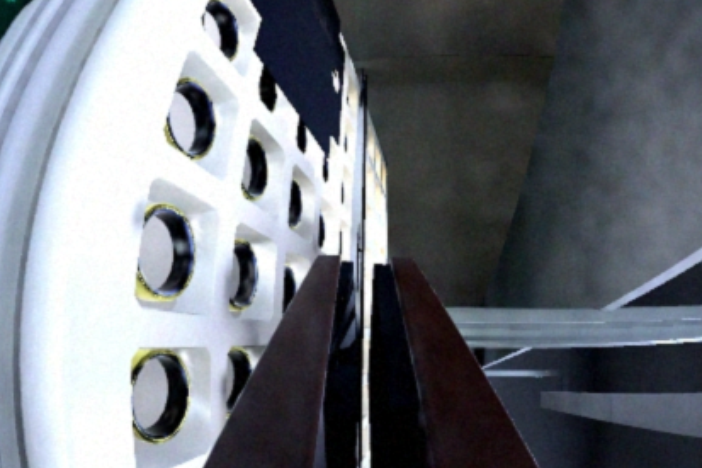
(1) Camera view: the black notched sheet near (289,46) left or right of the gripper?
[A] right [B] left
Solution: B
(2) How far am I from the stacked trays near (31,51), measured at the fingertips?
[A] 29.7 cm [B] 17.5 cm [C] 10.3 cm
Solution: B
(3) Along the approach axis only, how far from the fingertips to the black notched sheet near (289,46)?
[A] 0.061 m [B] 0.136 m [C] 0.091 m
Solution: C
